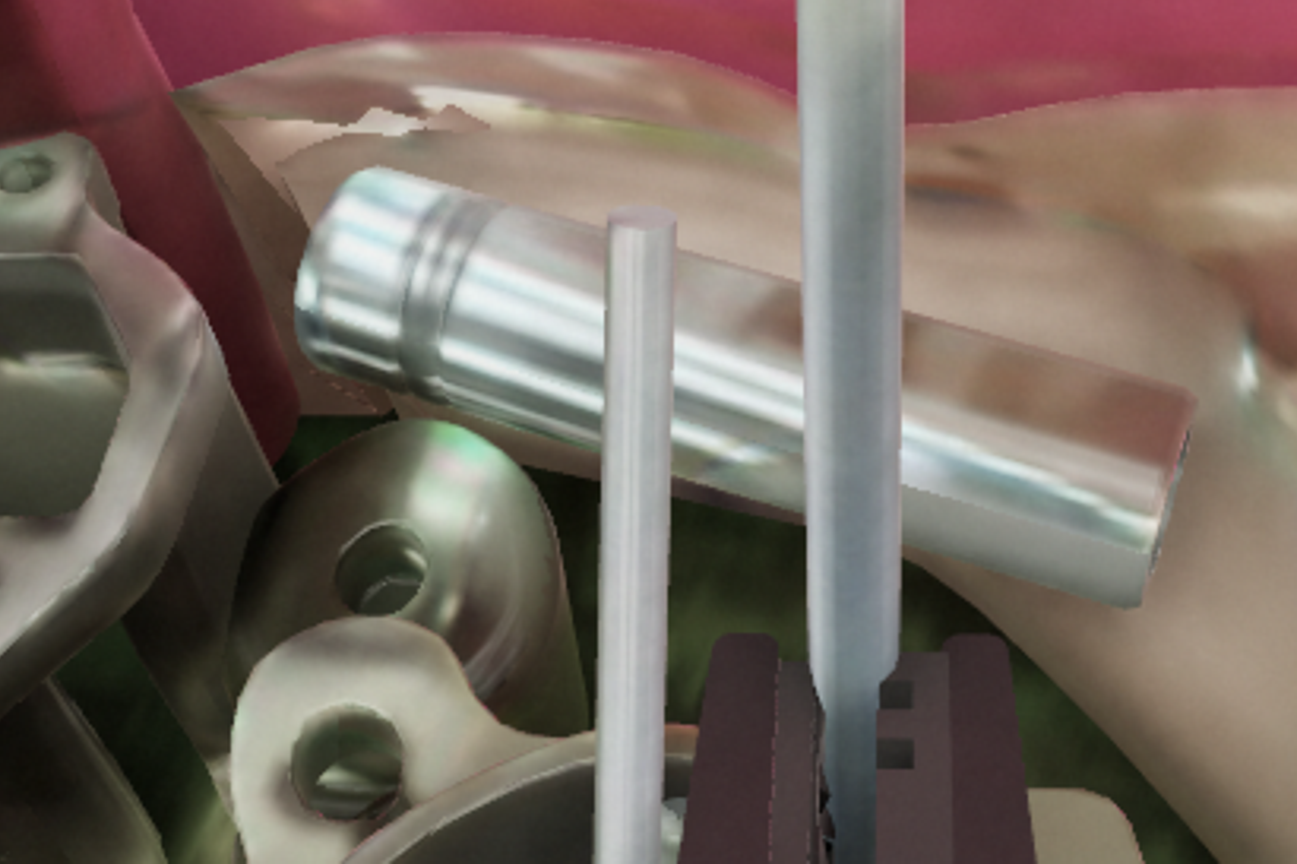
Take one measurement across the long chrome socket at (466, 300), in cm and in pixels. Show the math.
Actual span ~ 2.4 cm
Edge pixels: (436, 405), (496, 196)
Span in the image = sqrt((496 - 436)**2 + (405 - 196)**2) = 217 px
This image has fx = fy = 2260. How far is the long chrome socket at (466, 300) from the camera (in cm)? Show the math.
Depth = focal length * actual span / span in the image = 2260 * 2.4 / 217 = 25.0 cm
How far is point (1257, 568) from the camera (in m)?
0.240
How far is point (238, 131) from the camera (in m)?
0.257
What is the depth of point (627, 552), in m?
0.158
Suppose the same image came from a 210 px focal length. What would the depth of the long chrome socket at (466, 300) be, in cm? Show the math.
Depth = focal length * actual span / span in the image = 210 * 2.4 / 217 = 2.3 cm
